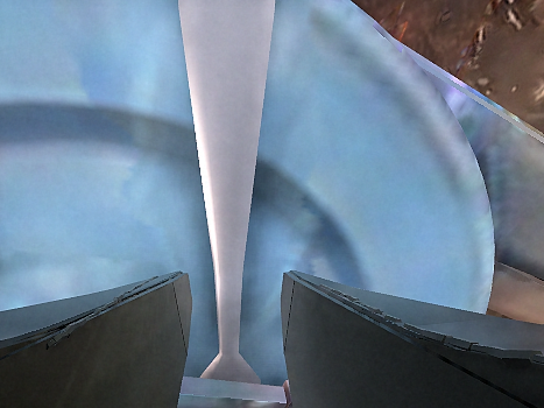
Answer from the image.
Could you work out how far sideways the hand needs to shift to line up with point (411, 140)?
Options: right 0.04 m | left 0.04 m
=> right 0.04 m
fingertips to point (90, 248) under 0.087 m?
Options: Yes | No
=> Yes
How far do the arm's fingertips sit from point (90, 287)?
Options: 0.09 m | 0.04 m
=> 0.04 m
